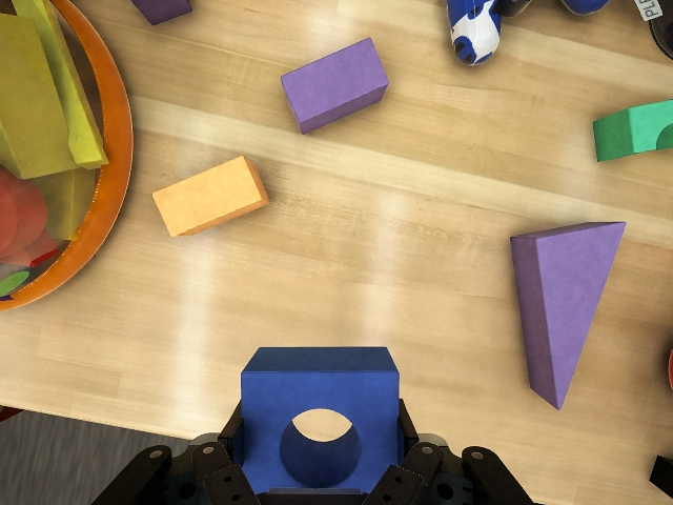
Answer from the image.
the green arch block at pixel (617, 138) camera range: 27 cm
which farther the orange block at pixel (209, 197) or point (566, 205): point (566, 205)
point (440, 280) depth value: 30 cm
point (596, 432) z distance from camera: 32 cm
the orange block at pixel (209, 197) / the green arch block at pixel (617, 138) distance: 33 cm
